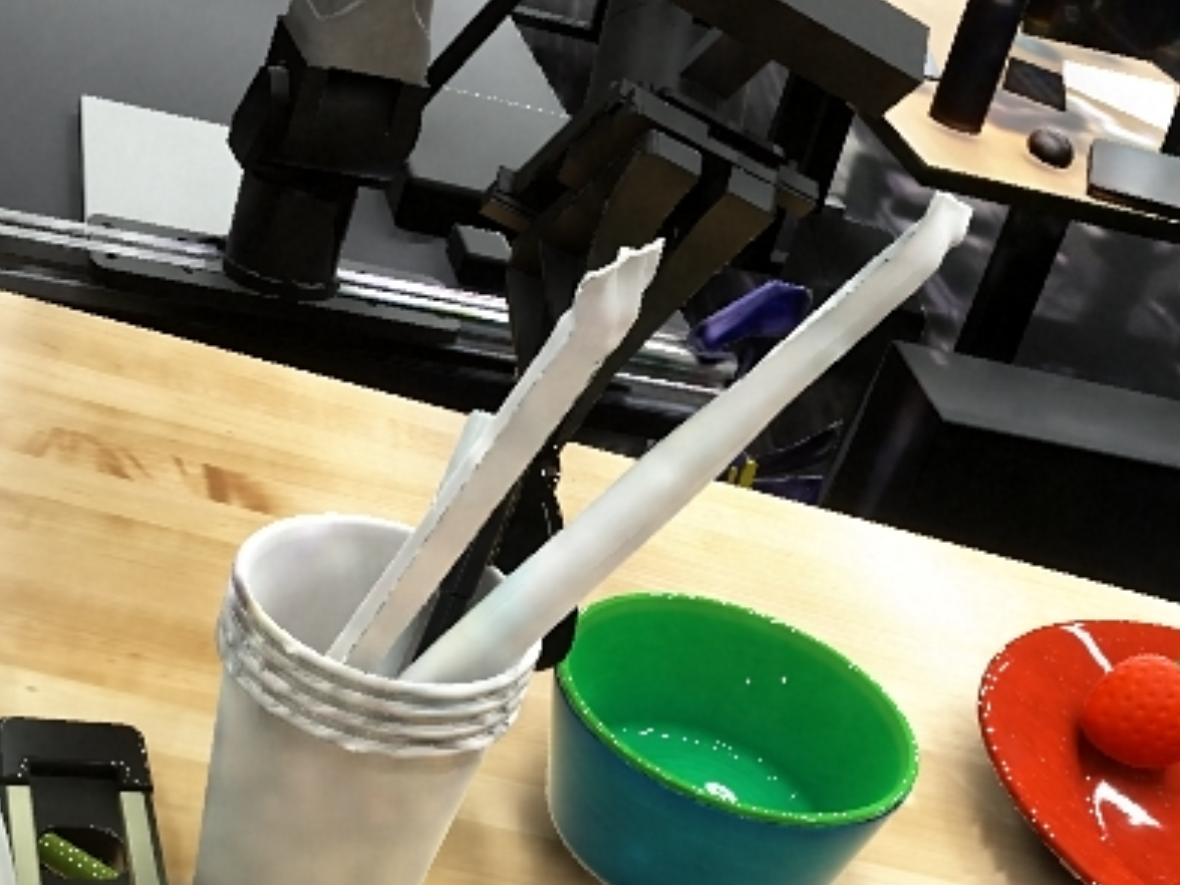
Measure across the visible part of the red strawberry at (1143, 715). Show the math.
True size ≈ 4.2 cm
Edges: (1143, 656), (1143, 767)
Size in the image = 767 - 656 = 111 px
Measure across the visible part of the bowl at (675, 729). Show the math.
True size ≈ 10.6 cm
Edges: (551, 692), (875, 836)
Size in the image = √((875 - 551)² + (836 - 692)²) = 355 px
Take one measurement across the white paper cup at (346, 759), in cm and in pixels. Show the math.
True size ≈ 6.5 cm
Edges: (217, 717), (462, 798)
Size in the image = √((462 - 217)² + (798 - 717)²) = 258 px
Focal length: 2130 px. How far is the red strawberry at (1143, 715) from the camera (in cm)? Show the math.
Depth = focal length × true size / size in the image = 2130 × 4.2 / 111 = 80.6 cm
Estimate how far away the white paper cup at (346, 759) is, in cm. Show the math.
Depth = focal length × true size / size in the image = 2130 × 6.5 / 258 = 53.7 cm
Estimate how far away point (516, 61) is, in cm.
180.1
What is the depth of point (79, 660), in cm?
66.1
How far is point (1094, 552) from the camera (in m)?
2.640
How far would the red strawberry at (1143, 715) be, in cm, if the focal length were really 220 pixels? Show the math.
Depth = focal length × true size / size in the image = 220 × 4.2 / 111 = 8.3 cm
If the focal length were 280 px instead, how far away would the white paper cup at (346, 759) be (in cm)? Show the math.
Depth = focal length × true size / size in the image = 280 × 6.5 / 258 = 7.1 cm
